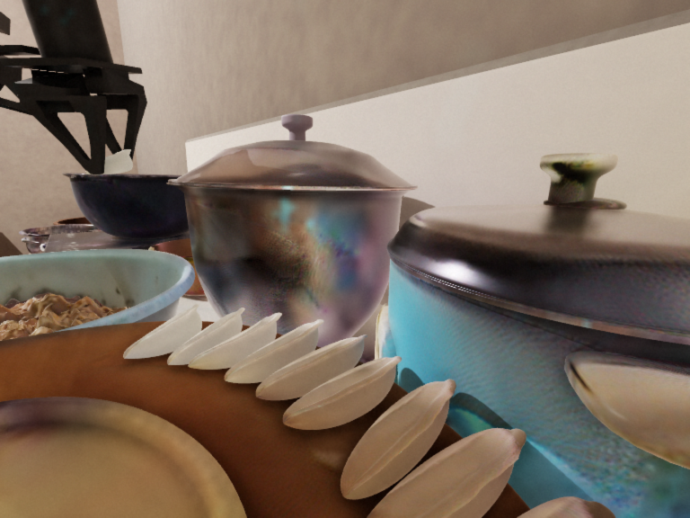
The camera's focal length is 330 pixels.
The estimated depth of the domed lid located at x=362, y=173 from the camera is 37.0 centimetres.
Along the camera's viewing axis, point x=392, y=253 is 22.1 centimetres out.
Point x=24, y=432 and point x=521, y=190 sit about 48.9 centimetres from each other.
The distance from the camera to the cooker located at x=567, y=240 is 14.4 centimetres.
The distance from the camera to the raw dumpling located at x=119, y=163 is 35.6 centimetres.
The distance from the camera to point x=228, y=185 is 32.1 centimetres.
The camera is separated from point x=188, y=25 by 137.5 centimetres.
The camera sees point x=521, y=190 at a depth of 42.3 centimetres.
